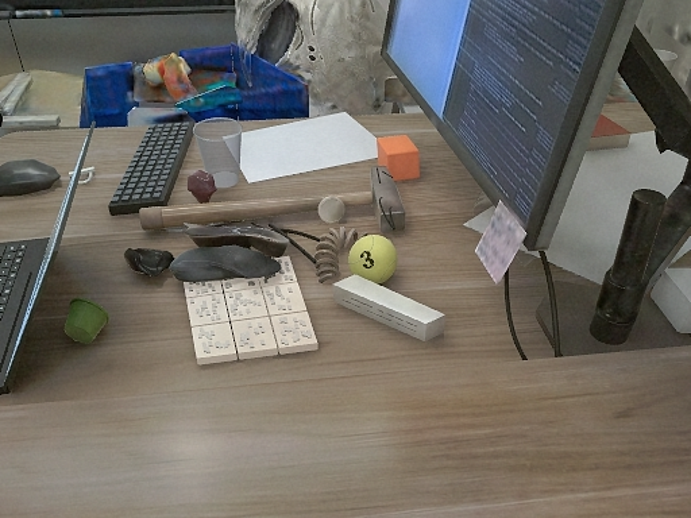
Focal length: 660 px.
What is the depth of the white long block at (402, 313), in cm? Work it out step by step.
Real size ≈ 15.4 cm
Edges: (333, 283), (444, 332)
Size in pixels = √((444 − 333)² + (332 − 283)²) = 121 px
Distance = focal length × real size ÷ size in pixels = 660 × 15.4 ÷ 121 = 84.0 cm
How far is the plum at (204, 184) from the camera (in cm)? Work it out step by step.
Real size ≈ 4.2 cm
Edges: (193, 194), (213, 177)
Size in pixels = √((213 − 193)² + (194 − 177)²) = 26 px
Distance = focal length × real size ÷ size in pixels = 660 × 4.2 ÷ 26 = 106.6 cm
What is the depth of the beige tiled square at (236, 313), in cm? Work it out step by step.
Real size ≈ 14.7 cm
Edges: (190, 322), (304, 302)
Size in pixels = √((304 − 190)² + (322 − 302)²) = 116 px
Distance = focal length × real size ÷ size in pixels = 660 × 14.7 ÷ 116 = 83.6 cm
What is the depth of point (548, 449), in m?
0.628
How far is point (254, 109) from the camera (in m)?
1.809
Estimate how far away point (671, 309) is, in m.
0.822
